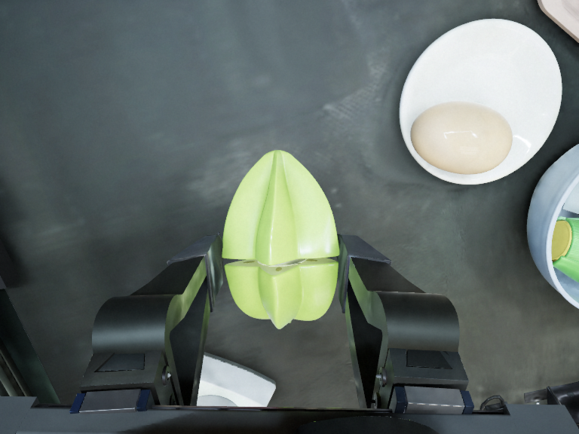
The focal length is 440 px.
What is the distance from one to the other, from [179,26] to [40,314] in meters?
0.230

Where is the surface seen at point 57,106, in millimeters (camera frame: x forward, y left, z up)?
(276, 146, 69)

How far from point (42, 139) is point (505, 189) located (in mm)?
310

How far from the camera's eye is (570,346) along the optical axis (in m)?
0.349

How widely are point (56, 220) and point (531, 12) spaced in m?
0.332

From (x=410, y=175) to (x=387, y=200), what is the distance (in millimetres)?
23

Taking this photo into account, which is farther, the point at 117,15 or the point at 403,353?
the point at 117,15

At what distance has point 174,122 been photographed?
0.281 metres

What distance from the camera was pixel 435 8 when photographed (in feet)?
0.862

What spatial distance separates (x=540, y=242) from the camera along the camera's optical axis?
265mm

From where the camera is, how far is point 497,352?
0.349 m

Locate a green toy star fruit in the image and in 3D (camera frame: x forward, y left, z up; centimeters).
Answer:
(261, 218), at (18.2, 1.1, -0.1)

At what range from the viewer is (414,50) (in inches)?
10.65

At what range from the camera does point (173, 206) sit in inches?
11.83

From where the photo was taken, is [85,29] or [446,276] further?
[446,276]

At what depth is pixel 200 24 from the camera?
26.2cm

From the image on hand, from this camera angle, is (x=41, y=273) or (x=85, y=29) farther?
(x=41, y=273)

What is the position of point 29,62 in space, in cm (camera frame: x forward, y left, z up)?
(26.7, 15.8, 9.4)
